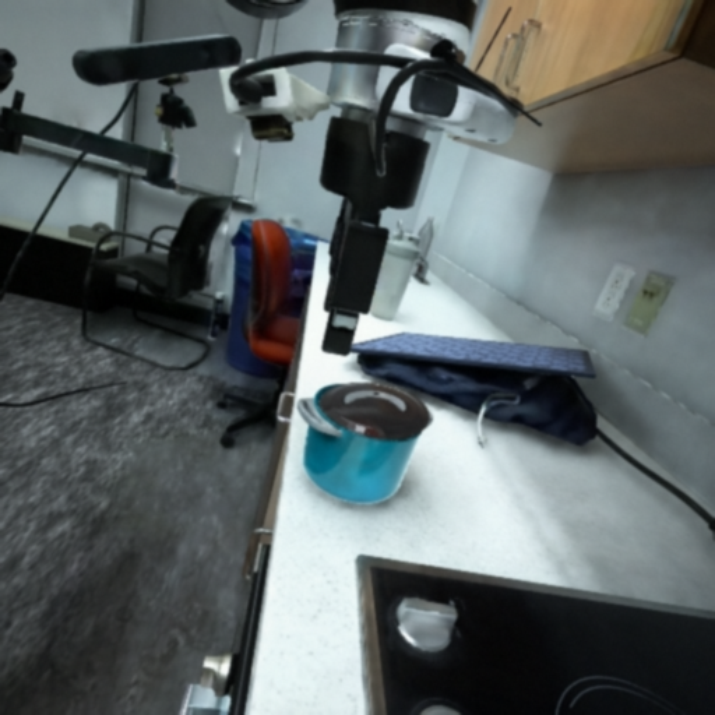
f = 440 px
Estimate the distance between the camera and the orange chair located at 279,264.

About 79.7 in from the camera.

In three-dimensional space, how far apart are the dark blue cloth located at 481,395 and the orange chair located at 279,264?

Best guess: 60.0 in.

How far back from the blue checkered panel located at 401,348 is pixel 173,666 along the optical axis?

11.2 in farther.

If you measured straight from pixel 173,666 to pixel 486,116 with a ruler, what would you get?

Estimated: 51.8 in.

